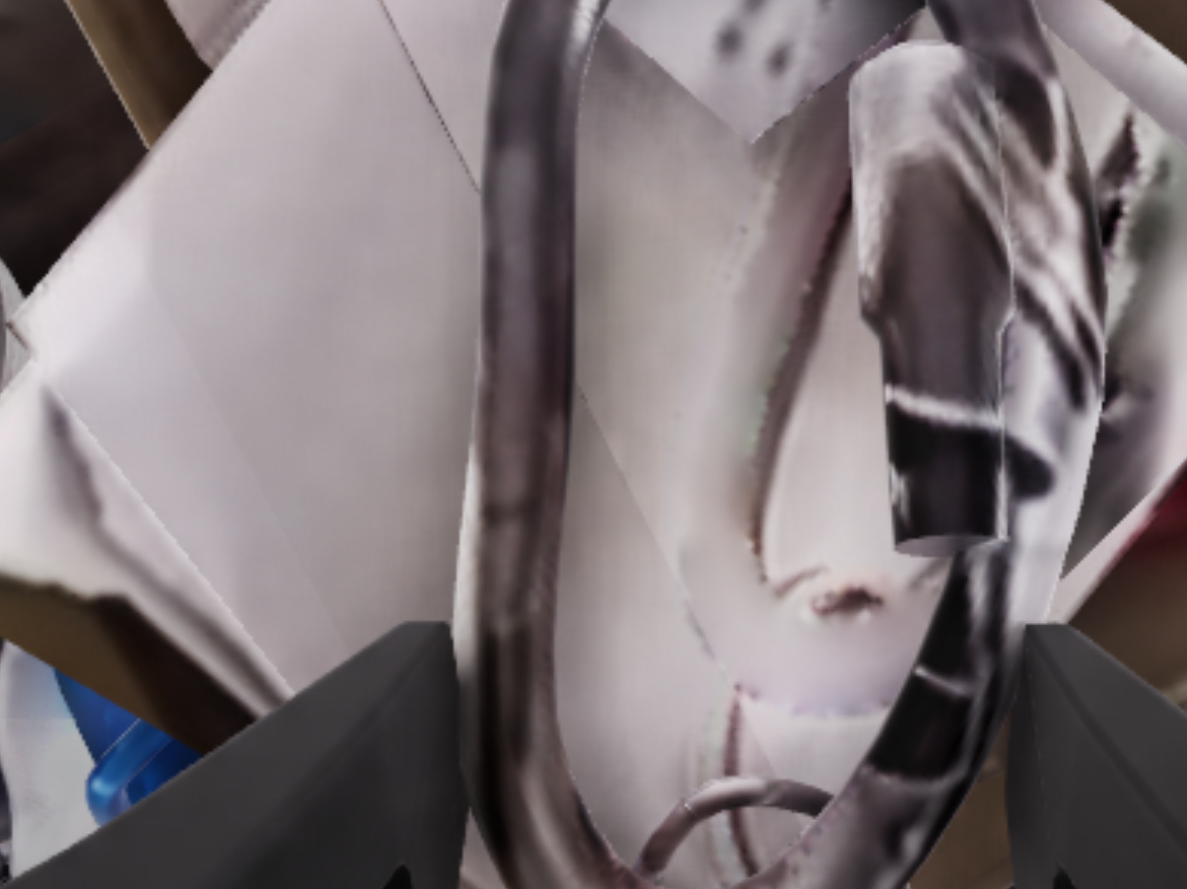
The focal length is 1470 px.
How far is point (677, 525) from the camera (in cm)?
11.2
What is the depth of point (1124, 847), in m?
0.065
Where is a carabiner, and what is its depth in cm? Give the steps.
Position in the image: (996, 245)
Endpoints: (469, 466), (1079, 501)
Apparent size = sqrt((1079 - 469)^2 + (501 - 466)^2) = 611 px
Real size: about 3.8 cm
Depth = focal length * real size / apparent size = 1470 * 3.8 / 611 = 9.1 cm
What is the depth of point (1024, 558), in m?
0.088
